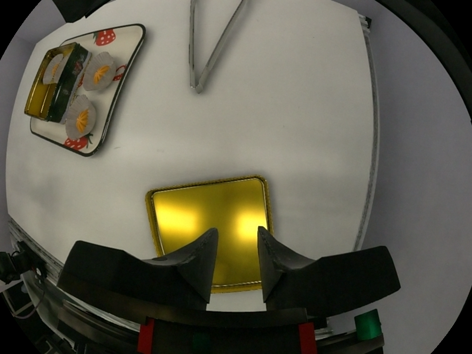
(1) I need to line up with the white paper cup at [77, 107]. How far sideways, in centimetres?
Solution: 30.2 centimetres left
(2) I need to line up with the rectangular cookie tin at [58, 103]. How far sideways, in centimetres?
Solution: 35.1 centimetres left
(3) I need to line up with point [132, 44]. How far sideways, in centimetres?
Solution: 20.0 centimetres left
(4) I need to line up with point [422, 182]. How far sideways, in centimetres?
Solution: 27.7 centimetres right
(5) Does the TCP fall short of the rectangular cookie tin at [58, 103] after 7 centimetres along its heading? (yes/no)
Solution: Yes
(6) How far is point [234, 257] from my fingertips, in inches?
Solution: 5.4 inches
